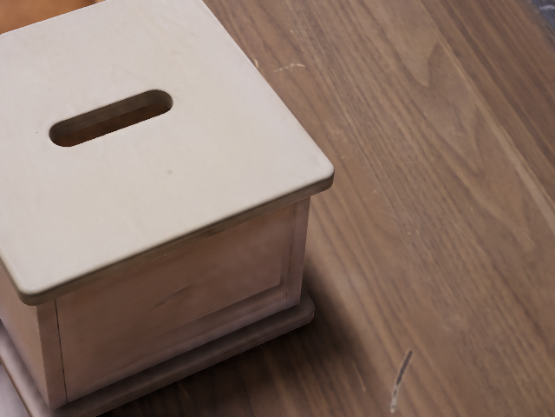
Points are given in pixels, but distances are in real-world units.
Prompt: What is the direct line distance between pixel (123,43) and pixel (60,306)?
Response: ~14.0 centimetres

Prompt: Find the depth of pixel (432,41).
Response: Roughly 83.4 centimetres from the viewpoint.

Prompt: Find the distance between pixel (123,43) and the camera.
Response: Its depth is about 65.5 centimetres.

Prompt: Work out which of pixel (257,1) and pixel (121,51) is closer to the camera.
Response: Pixel (121,51) is nearer.

